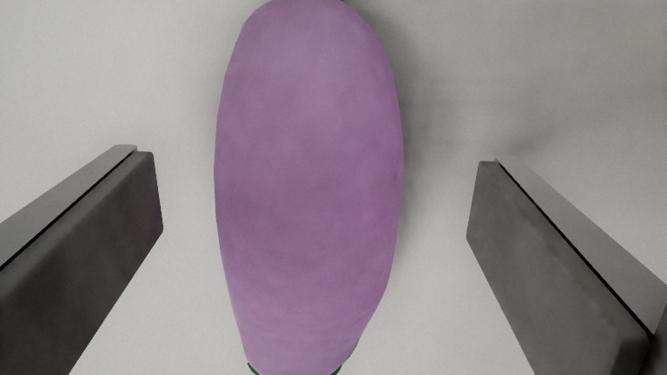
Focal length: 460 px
<question>what's the side-to-side gap from the fingers to the spot at pixel (111, 4)
(Unit: cm) Tell me briefly.</question>
<answer>Looks like 5 cm to the left.</answer>
<question>what's the side-to-side gap from the fingers to the spot at pixel (517, 139)
(Unit: cm) Tell me briefly.</question>
<answer>Looks like 5 cm to the right.</answer>
<question>what's the side-to-side gap from the fingers to the spot at pixel (658, 108)
(Unit: cm) Tell me briefly.</question>
<answer>Looks like 8 cm to the right.</answer>
<question>would 1.9 cm of forward travel leave the gripper short of the spot at pixel (517, 139)
Reply YES or NO.</question>
<answer>YES</answer>
<question>Up or down, and how much, to bring the fingers in line with the spot at pixel (658, 108) in the wrist camera picture? (Unit: cm) Tell me briefly.</question>
<answer>Looks like 1 cm up.</answer>
